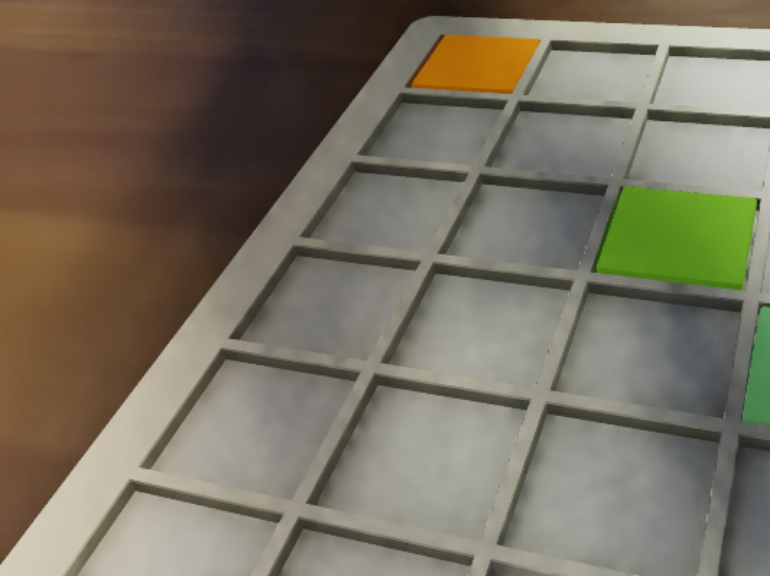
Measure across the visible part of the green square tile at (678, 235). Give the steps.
Physical span ≈ 2.6 cm
Opposite edges: (609, 227), (749, 244)
Span in pixels = √((749 − 609)² + (244 − 227)²) = 141 px
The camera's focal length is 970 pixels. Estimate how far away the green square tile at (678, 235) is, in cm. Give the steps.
Depth = focal length × physical span ÷ span in pixels = 970 × 2.6 ÷ 141 = 17.9 cm
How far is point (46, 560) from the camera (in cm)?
14.2
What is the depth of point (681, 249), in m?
0.178
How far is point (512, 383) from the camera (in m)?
0.162
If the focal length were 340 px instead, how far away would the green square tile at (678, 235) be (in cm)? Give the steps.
Depth = focal length × physical span ÷ span in pixels = 340 × 2.6 ÷ 141 = 6.3 cm
